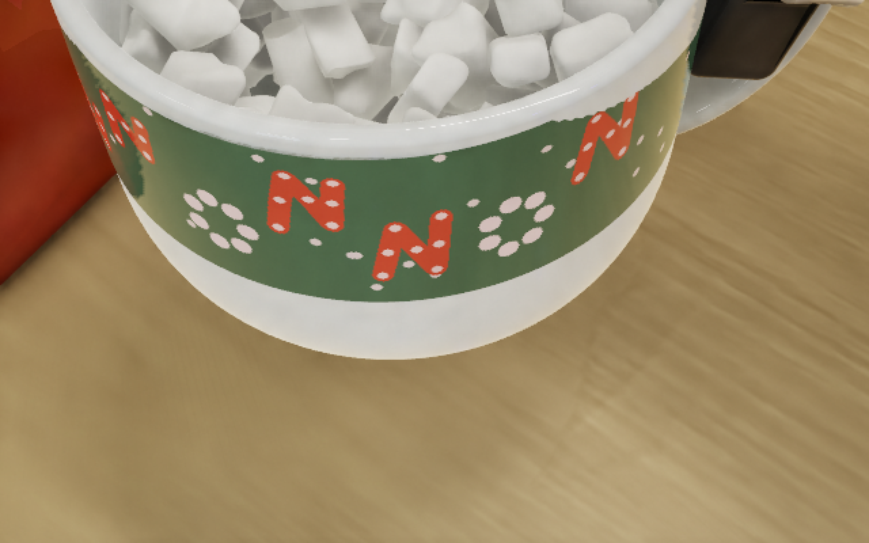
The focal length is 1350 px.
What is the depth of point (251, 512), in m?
0.308
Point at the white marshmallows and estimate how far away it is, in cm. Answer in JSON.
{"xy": [513, 72], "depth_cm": 23.4}
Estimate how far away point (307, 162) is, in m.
0.208
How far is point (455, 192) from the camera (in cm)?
21.5
